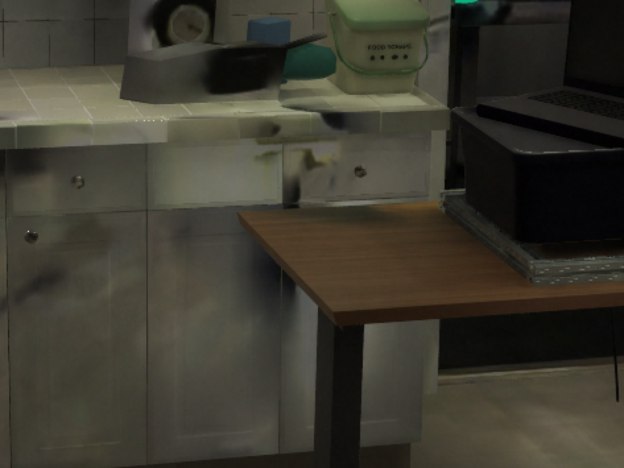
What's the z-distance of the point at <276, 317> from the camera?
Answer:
about 500 centimeters
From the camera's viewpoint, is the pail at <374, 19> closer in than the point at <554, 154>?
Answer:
no
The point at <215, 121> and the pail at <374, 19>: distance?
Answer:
about 47 centimeters
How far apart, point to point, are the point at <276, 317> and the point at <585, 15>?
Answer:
about 117 centimeters
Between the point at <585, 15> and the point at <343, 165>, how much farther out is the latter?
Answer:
about 72 centimeters
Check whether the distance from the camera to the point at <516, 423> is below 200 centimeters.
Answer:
no
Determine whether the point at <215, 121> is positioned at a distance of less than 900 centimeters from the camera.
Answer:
yes
